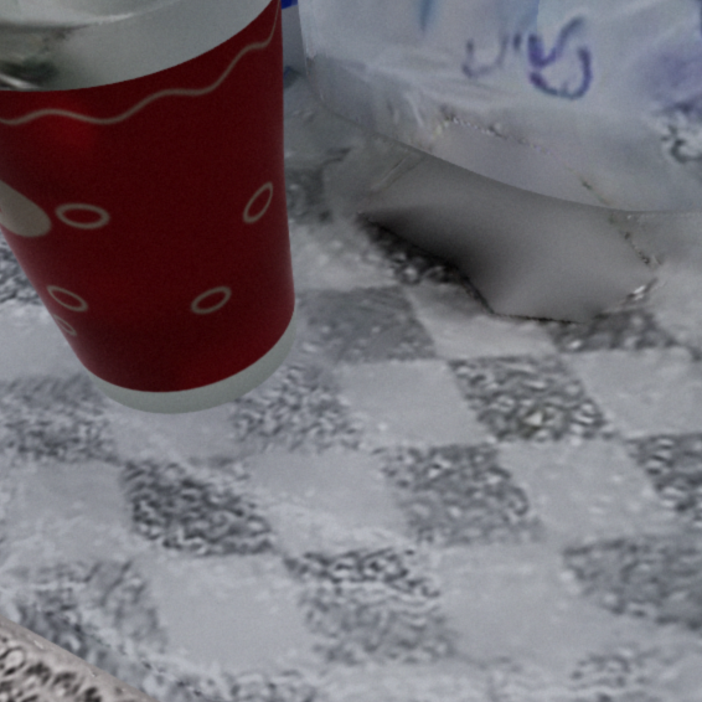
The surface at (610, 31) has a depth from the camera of 31.0 cm.
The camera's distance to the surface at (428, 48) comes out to 33.9 cm.
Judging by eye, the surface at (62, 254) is 24.9 cm from the camera.
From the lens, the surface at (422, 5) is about 33.4 cm away.
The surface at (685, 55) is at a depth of 31.1 cm.
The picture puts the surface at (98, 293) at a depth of 25.7 cm.
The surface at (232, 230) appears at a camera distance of 25.4 cm.
